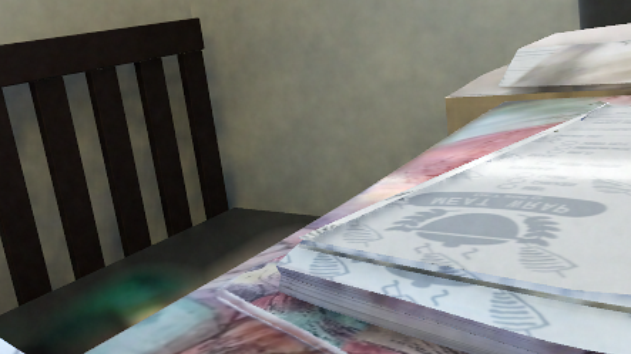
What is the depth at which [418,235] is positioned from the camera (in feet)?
0.833

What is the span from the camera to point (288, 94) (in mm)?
1617

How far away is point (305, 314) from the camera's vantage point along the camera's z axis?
0.806 ft

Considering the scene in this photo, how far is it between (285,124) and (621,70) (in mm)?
1135

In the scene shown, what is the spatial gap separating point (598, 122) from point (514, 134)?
0.078 m

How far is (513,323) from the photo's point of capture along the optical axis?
7.37 inches

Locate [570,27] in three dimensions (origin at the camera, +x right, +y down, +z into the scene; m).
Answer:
(0.451, -0.265, 1.202)

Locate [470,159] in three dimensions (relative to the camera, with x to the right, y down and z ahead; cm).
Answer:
(9.8, -1.1, 42.6)

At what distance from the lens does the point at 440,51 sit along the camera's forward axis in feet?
4.451

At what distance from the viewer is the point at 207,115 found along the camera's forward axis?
5.575 feet

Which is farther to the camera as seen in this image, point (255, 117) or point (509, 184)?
point (255, 117)

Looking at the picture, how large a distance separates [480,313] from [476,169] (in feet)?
0.487

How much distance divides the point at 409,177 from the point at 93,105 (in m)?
1.178

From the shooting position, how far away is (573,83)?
1.911ft

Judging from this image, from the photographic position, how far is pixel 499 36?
128.0 centimetres

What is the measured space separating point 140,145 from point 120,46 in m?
0.267

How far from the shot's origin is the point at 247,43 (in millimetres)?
1649

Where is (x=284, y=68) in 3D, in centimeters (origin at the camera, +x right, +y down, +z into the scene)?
(-7.7, -26.3, 160.3)

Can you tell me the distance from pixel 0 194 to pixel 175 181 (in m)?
0.454
